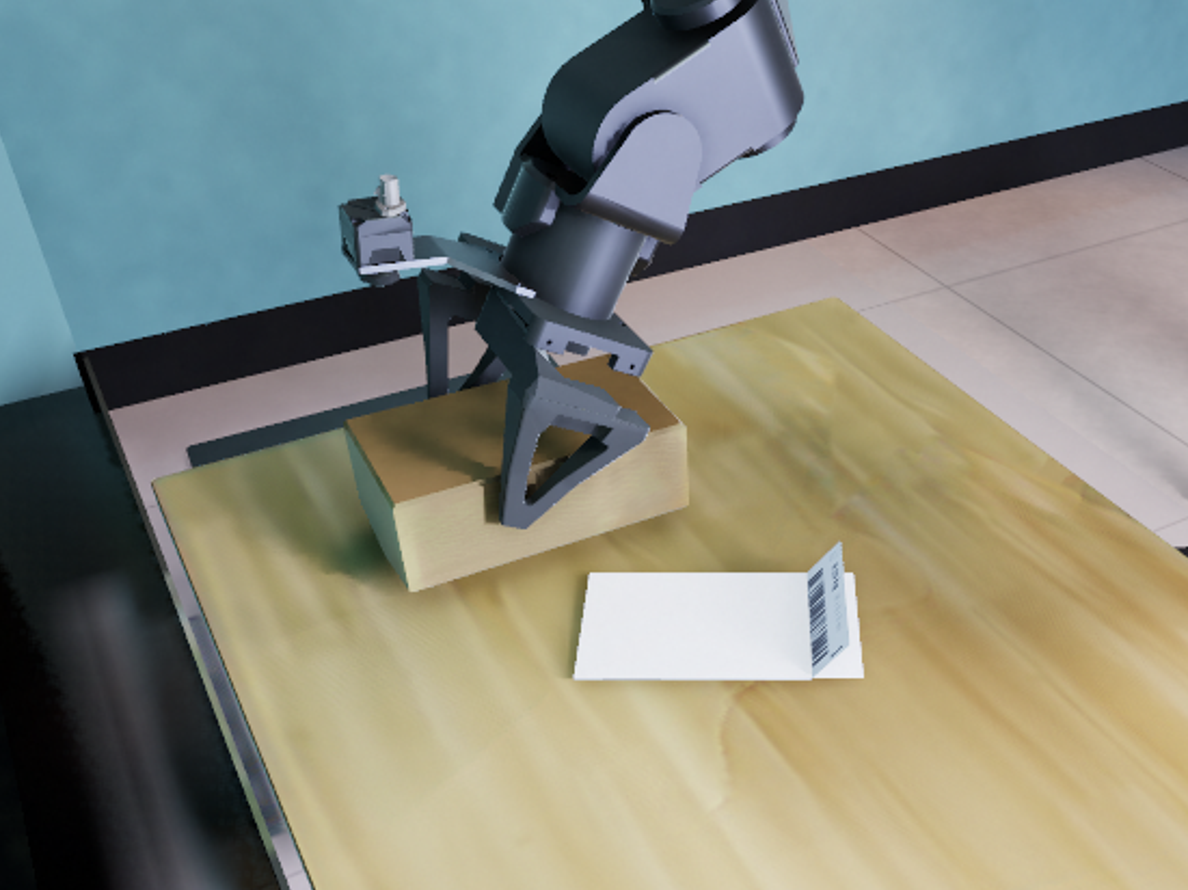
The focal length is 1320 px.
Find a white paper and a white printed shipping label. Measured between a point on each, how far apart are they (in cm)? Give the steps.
White paper: pixel (731, 610), depth ~ 63.1 cm
White printed shipping label: pixel (832, 612), depth ~ 61.1 cm
Gap across the image ~ 4.7 cm
Depth gap = 63.1 - 61.1 = 2.0 cm
Straight-line distance = sqrt(gap across the image**2 + depth gap**2) = sqrt(4.7**2 + 2.0**2) = 5.1 cm
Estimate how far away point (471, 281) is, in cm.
66.5
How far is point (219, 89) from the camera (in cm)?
202.7
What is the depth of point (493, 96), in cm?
225.1
